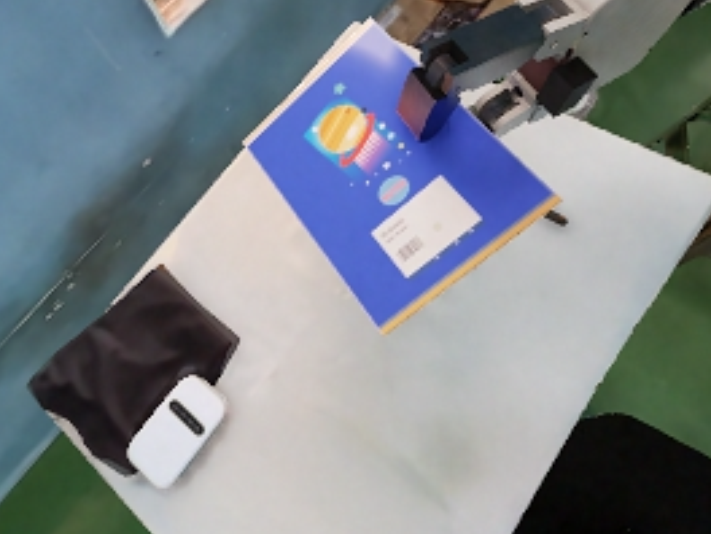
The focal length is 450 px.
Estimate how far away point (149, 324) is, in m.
0.540
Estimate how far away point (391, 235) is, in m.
0.364
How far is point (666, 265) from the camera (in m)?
0.463
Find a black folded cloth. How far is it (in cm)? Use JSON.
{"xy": [122, 373], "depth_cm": 51.7}
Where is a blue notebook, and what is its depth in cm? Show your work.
Position in the image: (332, 149)
Endpoints: (307, 231), (466, 110)
Apparent span = sqrt((466 - 307)^2 + (231 - 110)^2) = 200 px
True span: about 16.2 cm
Distance from the camera = focal length * true span / apparent span = 450 * 16.2 / 200 = 36.5 cm
